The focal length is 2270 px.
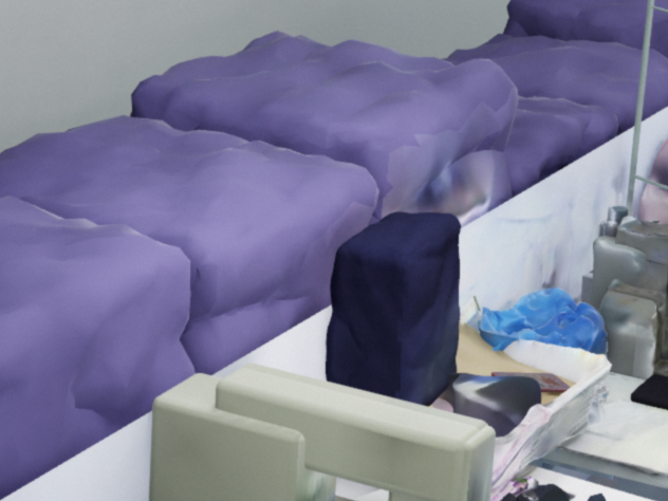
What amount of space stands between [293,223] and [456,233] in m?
0.359

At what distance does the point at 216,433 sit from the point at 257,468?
90mm

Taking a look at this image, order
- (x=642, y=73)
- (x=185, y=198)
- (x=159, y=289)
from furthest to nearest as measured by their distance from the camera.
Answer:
(x=642, y=73), (x=185, y=198), (x=159, y=289)

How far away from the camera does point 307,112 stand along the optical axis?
464.7cm

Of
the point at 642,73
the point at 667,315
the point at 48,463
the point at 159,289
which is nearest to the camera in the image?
the point at 48,463

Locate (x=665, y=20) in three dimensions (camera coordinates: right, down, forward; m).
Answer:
(0.941, -0.653, 6.446)

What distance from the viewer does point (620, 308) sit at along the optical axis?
16.561 ft

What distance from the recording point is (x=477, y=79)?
497.8 centimetres

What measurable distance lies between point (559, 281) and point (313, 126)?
1051mm

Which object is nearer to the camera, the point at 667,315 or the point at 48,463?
the point at 48,463

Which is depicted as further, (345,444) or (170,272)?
(170,272)

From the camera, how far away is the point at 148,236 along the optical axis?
4.039 meters

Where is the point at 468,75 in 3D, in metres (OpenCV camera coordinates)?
(0.296, -0.384, 4.984)

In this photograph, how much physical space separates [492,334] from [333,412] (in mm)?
1258

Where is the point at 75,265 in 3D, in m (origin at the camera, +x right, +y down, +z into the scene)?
(-0.423, 0.025, 3.714)

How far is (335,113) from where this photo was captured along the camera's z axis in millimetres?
4674

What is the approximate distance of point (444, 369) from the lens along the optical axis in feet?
14.481

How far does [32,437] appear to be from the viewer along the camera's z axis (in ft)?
11.618

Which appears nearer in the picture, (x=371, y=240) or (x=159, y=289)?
(x=159, y=289)

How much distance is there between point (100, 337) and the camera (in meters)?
3.678

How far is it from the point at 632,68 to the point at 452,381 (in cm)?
204.5

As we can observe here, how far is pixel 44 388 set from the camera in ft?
11.655

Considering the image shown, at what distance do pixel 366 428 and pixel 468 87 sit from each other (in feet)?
4.999
